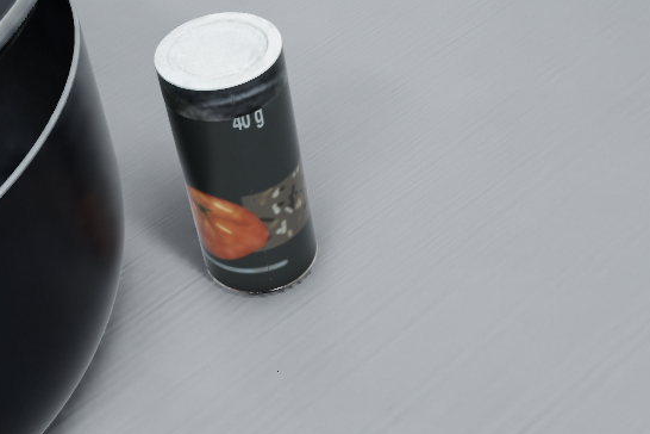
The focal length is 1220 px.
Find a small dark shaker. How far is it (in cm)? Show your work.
Position in the image: (222, 168)
Edges: (189, 202), (305, 179)
Apparent span = √((305 - 189)² + (202 - 179)²) = 118 px
Physical span ≈ 4.0 cm
Distance from the camera = focal length · physical span / apparent span = 1220 · 4.0 / 118 = 41.4 cm
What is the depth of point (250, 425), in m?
0.38
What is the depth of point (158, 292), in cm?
43.2
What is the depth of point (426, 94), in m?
0.49
